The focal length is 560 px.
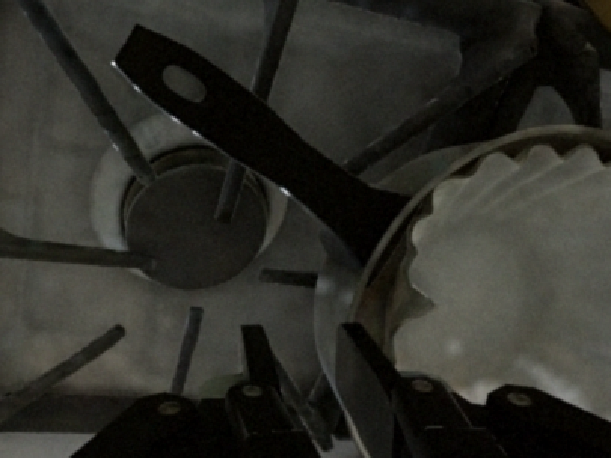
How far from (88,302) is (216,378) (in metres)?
0.19

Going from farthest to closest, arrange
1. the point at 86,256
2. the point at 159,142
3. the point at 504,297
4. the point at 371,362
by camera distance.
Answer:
1. the point at 504,297
2. the point at 159,142
3. the point at 86,256
4. the point at 371,362

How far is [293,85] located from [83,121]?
100 millimetres

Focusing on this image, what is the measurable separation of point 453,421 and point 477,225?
176mm

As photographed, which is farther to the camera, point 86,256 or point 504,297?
point 504,297

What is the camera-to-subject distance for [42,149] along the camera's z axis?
24.7 cm

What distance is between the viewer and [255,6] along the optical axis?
242 mm

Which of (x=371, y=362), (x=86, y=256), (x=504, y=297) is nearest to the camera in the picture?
(x=371, y=362)

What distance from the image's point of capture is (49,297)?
289mm

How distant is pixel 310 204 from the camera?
197 mm

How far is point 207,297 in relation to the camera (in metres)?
0.32

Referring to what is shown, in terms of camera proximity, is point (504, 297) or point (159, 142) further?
point (504, 297)

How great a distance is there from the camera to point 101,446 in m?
0.10

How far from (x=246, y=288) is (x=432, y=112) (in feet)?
0.49

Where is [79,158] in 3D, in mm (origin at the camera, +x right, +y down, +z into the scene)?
(-108, -34, 256)

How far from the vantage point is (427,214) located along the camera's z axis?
213 mm

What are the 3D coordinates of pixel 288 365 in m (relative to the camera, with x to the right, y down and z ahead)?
(-0.012, 0.087, 0.361)

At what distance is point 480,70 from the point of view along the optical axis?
0.24 metres

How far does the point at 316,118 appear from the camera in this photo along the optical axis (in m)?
0.28

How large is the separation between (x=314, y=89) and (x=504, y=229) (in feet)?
0.36

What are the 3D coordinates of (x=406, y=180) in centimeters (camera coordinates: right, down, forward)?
(3.8, -1.9, 23.0)

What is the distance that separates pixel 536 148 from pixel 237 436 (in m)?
0.17
